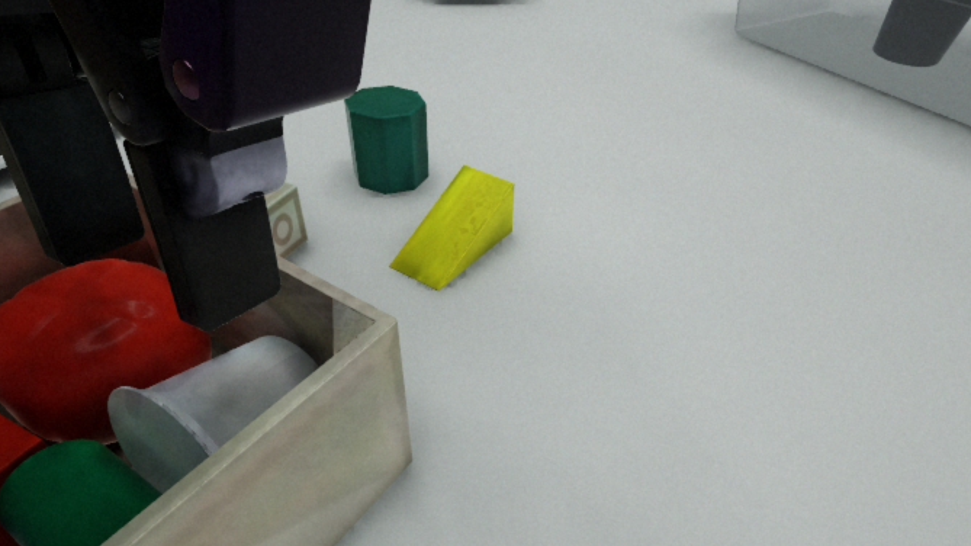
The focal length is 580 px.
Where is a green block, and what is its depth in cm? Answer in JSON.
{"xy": [391, 135], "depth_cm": 28.1}
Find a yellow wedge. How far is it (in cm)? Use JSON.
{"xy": [446, 243], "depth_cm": 25.7}
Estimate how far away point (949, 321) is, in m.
0.248
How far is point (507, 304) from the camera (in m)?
0.246
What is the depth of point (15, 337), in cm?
16.0
